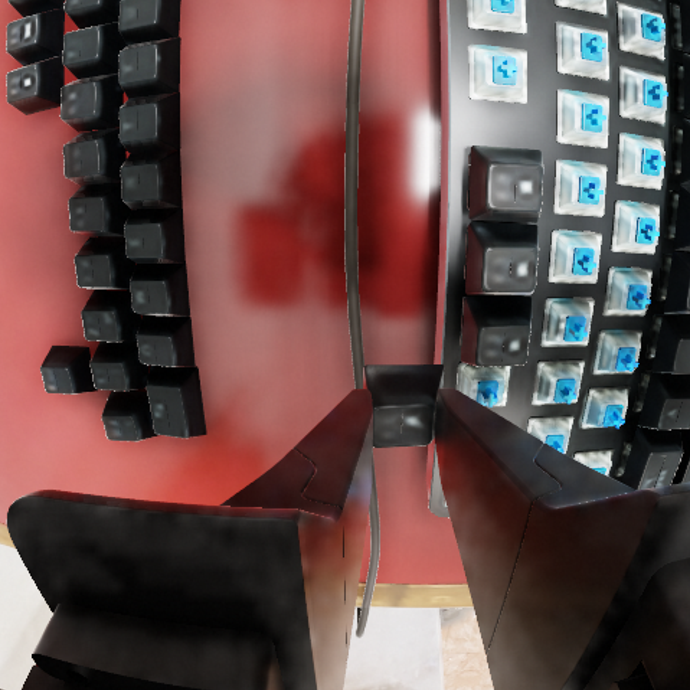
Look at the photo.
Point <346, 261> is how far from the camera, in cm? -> I'd estimate 14.3 centimeters.
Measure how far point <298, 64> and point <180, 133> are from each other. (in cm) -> I get 4.2 centimeters.
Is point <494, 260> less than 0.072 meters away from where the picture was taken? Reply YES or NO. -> NO
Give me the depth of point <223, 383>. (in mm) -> It's roughly 166 millimeters from the lens.
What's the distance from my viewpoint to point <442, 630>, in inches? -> 54.8 inches, roughly.
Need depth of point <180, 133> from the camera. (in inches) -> The depth is 5.3 inches.
